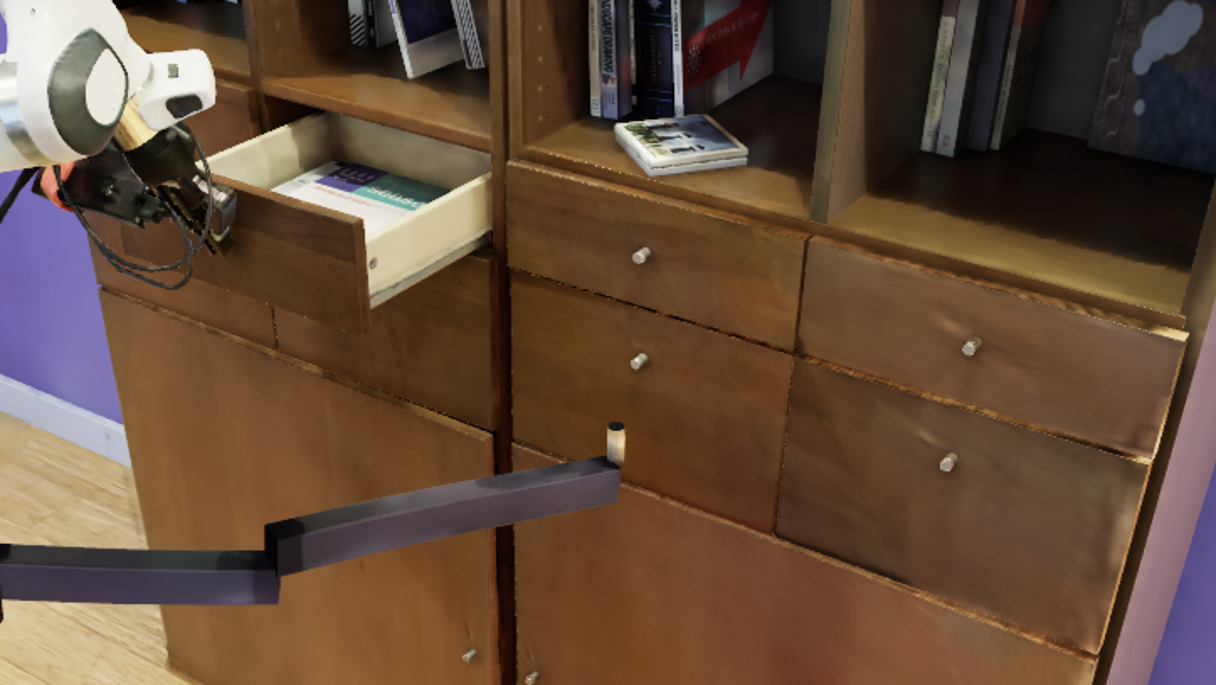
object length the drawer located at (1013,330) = 1.1 ft
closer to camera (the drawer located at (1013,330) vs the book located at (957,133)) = the drawer
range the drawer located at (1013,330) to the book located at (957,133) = 1.0 ft
